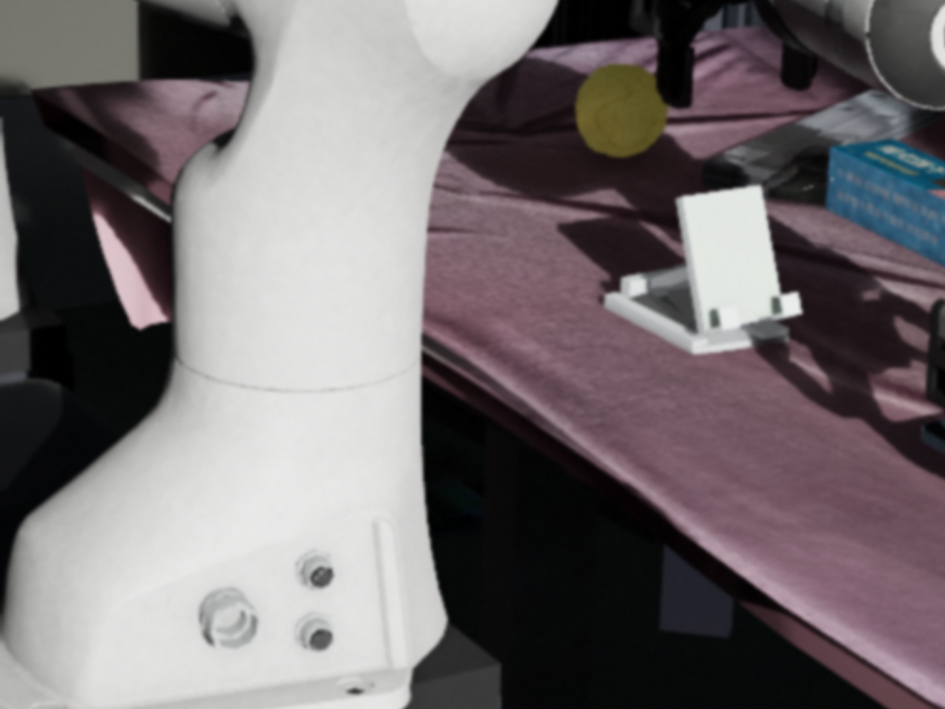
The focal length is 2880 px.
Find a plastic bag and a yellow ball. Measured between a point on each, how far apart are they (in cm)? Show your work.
Plastic bag: at (811, 186), depth ≈ 204.0 cm
Yellow ball: at (623, 109), depth ≈ 210.2 cm
Offset in the image plane ≈ 14.9 cm
Depth offset = 210.2 − 204.0 = 6.2 cm
Total distance = √(offset in the image plane² + depth offset²) = √(14.9² + 6.2²) = 16.1 cm
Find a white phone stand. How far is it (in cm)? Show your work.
Position in the image: (714, 234)
Edges: (686, 195), (709, 352)
Size in the image = √((709 − 686)² + (352 − 195)²) = 159 px
True size ≈ 9.7 cm
Depth = focal length × true size ÷ size in the image = 2880 × 9.7 ÷ 159 = 175.7 cm
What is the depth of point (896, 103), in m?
2.270
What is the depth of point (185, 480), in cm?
124.4
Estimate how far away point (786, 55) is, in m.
1.757
